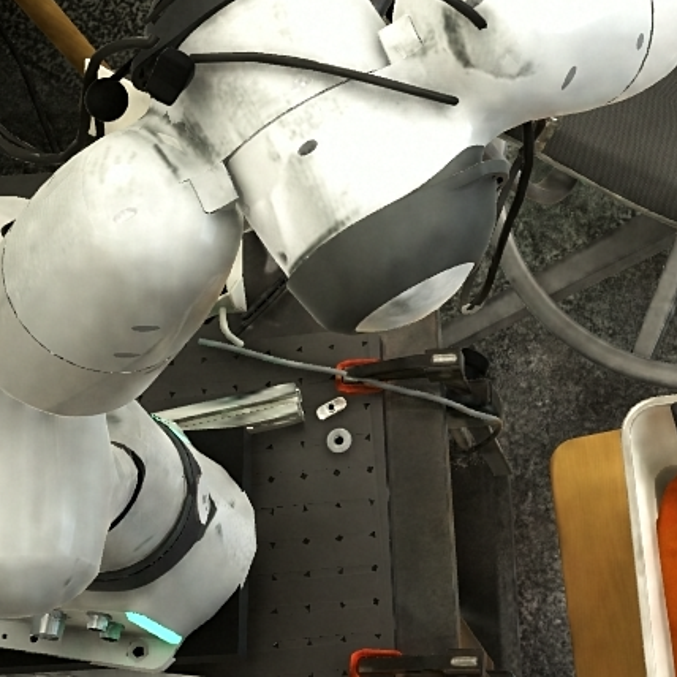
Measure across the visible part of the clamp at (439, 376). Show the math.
Physical span: about 12.4 cm
Endpoints: (344, 361), (493, 385)
Span in the image = sqrt((493 - 344)^2 + (385 - 361)^2) = 151 px
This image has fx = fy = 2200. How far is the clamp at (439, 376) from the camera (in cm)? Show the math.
Distance from the camera = focal length * physical span / span in the image = 2200 * 12.4 / 151 = 180.7 cm
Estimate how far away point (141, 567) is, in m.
1.469
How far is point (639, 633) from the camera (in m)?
1.776
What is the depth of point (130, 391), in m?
1.181
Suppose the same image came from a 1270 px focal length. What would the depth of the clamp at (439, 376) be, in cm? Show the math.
Distance from the camera = focal length * physical span / span in the image = 1270 * 12.4 / 151 = 104.3 cm
